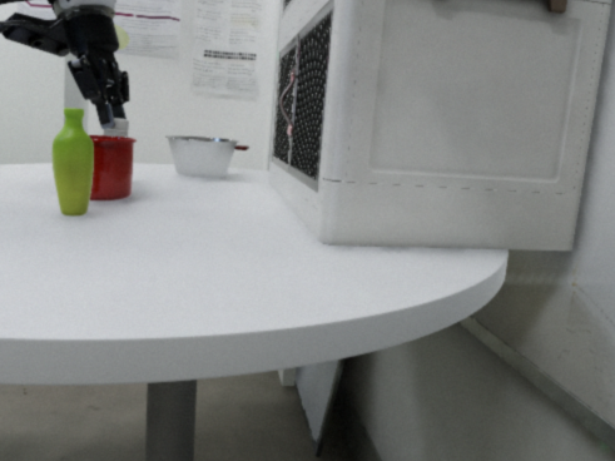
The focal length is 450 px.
Of the two, the toy pot at (187, 152) and the green bottle-shaped container at (67, 163), the farther is the toy pot.
Taking its longest dimension, the green bottle-shaped container at (67, 163) measures about 12.0 cm.
